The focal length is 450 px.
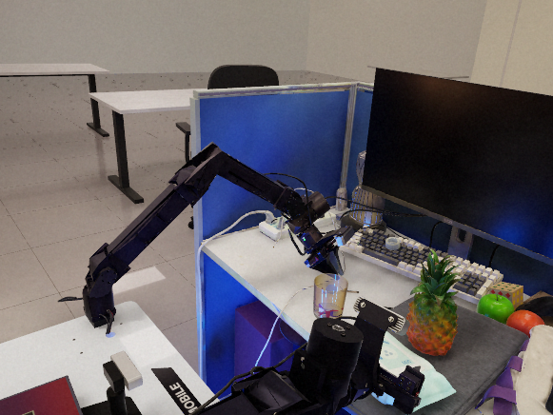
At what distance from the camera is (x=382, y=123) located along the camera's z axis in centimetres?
129.1

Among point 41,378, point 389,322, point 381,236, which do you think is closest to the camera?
point 389,322

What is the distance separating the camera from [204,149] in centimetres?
104.5

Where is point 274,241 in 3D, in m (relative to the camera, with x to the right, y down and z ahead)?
(-0.005, 0.107, 1.427)

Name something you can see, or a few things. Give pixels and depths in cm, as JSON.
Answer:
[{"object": "black monitor", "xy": [508, 177], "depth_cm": 103.5}, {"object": "pineapple", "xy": [432, 329], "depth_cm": 88.2}, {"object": "clear cup", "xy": [324, 298], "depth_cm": 102.0}, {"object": "white bag", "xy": [511, 396], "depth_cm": 79.0}]

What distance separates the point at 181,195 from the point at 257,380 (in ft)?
1.845

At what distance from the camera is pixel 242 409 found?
46.7 centimetres

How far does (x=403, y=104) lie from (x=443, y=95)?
0.403ft

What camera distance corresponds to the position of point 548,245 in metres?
0.995

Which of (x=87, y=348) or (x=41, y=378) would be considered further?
(x=87, y=348)

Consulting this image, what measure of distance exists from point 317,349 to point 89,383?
0.545 meters

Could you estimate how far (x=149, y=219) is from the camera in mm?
975

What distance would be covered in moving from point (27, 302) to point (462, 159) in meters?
2.178

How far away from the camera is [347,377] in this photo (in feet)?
1.699

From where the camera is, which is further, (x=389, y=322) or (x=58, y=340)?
(x=58, y=340)

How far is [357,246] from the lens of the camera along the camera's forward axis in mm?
1341

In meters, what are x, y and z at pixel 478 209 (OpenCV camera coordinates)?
(0.507, 0.006, 1.113)

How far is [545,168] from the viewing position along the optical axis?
38.05 inches
